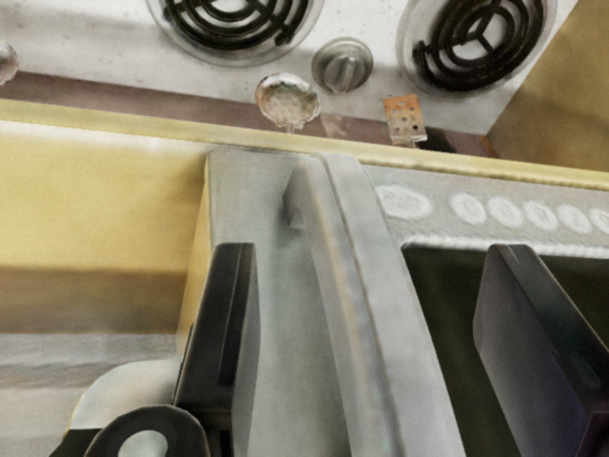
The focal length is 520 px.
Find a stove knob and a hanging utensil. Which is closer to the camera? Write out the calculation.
Stove knob: at (340, 76), depth ~ 43.7 cm
Hanging utensil: at (297, 102), depth ~ 38.1 cm
Depths: 38.1 < 43.7
Closer: hanging utensil
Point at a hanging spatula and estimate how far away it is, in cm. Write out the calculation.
Location: (412, 100)
Edge pixels: (388, 125), (422, 118)
Size in the image = sqrt((422 - 388)**2 + (125 - 118)**2) = 35 px
Physical size ~ 2.8 cm
Distance from the camera = focal length * physical size / size in the image = 520 * 2.8 / 35 = 41.6 cm
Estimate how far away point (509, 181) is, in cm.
21.3
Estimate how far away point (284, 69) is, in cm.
44.2
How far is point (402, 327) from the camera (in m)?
0.108
